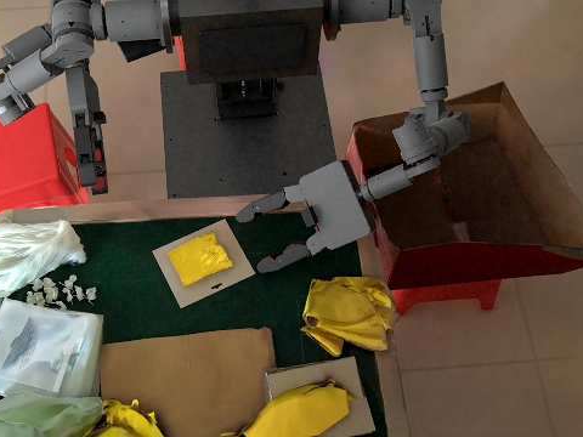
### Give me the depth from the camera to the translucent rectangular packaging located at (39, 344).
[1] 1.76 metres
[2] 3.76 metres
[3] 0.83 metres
1

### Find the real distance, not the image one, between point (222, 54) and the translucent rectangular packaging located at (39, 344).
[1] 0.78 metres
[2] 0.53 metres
1

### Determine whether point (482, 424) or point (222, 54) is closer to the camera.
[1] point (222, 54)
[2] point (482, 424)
1

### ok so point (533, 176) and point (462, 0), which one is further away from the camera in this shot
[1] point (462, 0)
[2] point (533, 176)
1

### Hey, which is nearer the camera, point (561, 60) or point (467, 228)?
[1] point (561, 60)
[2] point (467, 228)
2

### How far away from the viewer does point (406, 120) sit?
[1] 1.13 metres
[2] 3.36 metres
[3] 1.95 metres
3

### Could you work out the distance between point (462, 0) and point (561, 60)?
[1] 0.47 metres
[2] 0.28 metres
1

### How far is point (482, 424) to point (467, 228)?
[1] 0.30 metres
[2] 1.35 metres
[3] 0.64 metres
3

